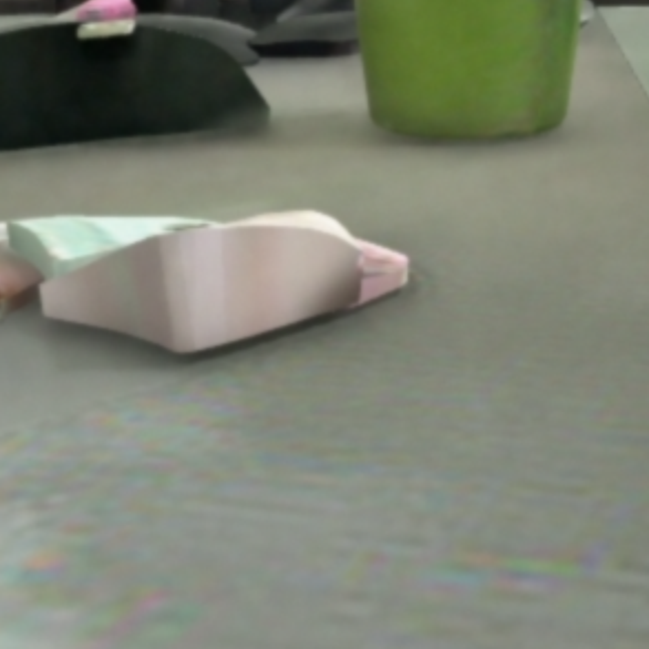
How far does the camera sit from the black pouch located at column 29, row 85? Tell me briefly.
398mm or so.
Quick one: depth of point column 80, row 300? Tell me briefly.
It's 245mm away.
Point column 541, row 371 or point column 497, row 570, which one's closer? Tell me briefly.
Point column 497, row 570 sits closer.
